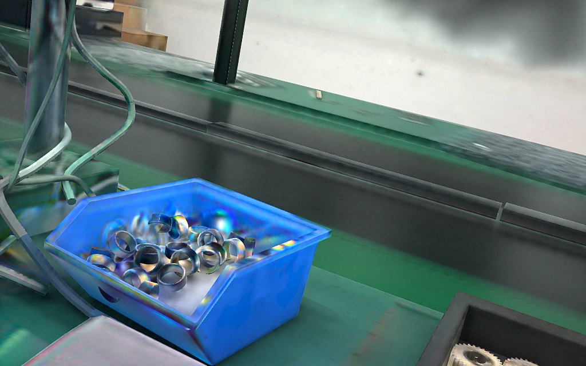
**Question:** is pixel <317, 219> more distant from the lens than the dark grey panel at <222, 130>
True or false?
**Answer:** false

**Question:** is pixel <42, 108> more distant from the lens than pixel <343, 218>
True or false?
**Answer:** false

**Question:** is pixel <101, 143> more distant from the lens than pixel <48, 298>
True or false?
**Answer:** true

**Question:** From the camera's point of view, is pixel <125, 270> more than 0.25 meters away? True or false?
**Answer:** true

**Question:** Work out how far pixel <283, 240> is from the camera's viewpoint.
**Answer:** Close to 0.43 meters.

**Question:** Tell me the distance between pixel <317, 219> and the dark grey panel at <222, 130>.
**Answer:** Somewhere around 0.35 meters.

